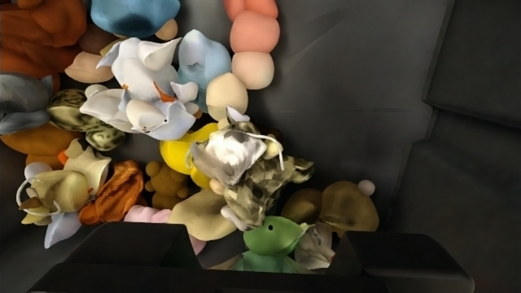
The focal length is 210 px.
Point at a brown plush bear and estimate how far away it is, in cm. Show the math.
Pixel: (352, 204)
Endpoints: (325, 188), (334, 237)
Size in pixels = √((334 - 325)² + (237 - 188)²) = 50 px
Real size ≈ 3.3 cm
Distance = focal length × real size / size in pixels = 210 × 3.3 / 50 = 13.9 cm
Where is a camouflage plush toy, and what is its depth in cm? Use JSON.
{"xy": [245, 167], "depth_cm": 10.1}
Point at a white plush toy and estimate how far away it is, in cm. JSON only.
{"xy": [159, 84], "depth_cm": 11.4}
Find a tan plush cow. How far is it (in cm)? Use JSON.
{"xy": [90, 167], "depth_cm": 16.4}
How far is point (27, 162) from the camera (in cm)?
17.3
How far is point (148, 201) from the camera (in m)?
0.210
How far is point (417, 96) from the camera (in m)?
0.136
